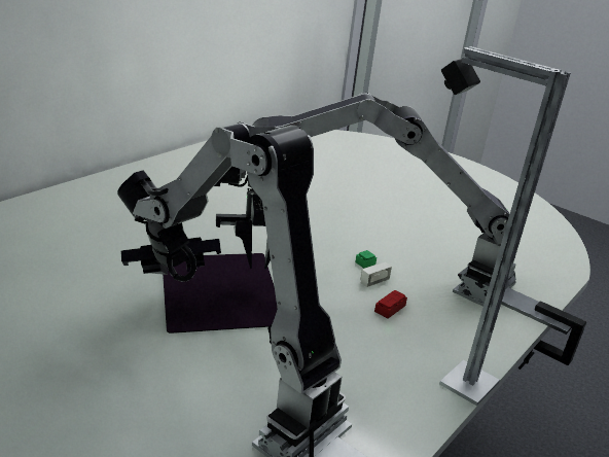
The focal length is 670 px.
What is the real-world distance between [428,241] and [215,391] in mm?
694

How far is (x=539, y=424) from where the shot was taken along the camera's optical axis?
82.83 inches

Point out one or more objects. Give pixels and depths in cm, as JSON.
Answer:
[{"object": "red toy brick", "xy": [383, 309], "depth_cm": 124.1}, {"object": "white toy brick", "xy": [383, 274], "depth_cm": 134.4}]

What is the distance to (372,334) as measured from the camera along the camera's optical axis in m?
1.196

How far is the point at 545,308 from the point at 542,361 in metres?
1.214

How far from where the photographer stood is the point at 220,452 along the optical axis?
0.919 meters

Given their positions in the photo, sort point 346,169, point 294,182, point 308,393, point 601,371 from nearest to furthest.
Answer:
1. point 294,182
2. point 308,393
3. point 346,169
4. point 601,371

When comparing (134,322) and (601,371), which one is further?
(601,371)

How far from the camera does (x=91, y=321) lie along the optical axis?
3.752ft

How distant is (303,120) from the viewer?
1.157m

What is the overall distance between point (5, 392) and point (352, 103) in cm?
71.4

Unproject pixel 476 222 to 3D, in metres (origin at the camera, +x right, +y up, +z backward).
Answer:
(0.326, 0.011, -1.263)

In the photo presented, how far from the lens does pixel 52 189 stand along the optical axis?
1.560 metres

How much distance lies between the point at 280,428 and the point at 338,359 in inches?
4.78

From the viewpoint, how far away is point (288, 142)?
0.799 meters

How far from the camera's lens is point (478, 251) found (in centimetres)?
131.7

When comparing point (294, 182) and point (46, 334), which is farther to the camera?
point (46, 334)

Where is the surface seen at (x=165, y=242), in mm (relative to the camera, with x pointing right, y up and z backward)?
(-212, -21, -1014)
